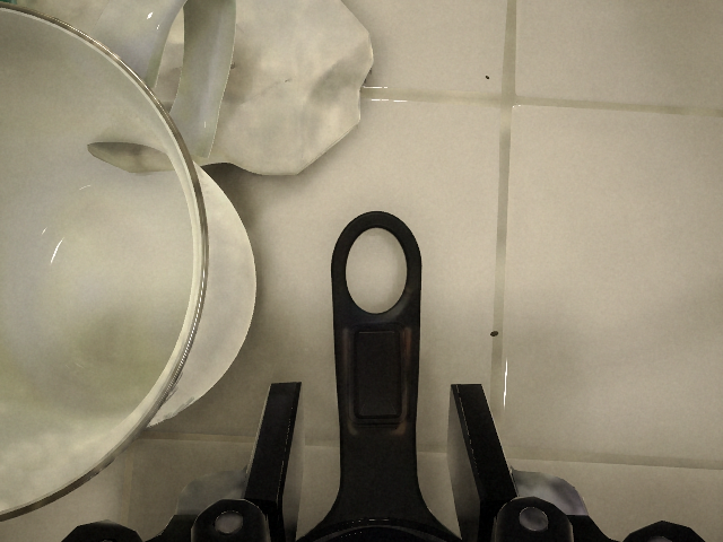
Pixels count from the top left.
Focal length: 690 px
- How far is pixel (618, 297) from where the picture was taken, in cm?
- around 22 cm
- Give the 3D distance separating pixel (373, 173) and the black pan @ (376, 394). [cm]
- around 8 cm
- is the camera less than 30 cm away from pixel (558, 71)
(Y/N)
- Y
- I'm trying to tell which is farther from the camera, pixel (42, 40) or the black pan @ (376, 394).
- the black pan @ (376, 394)
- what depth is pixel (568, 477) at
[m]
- around 0.21 m
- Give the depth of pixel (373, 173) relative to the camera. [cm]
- around 22 cm
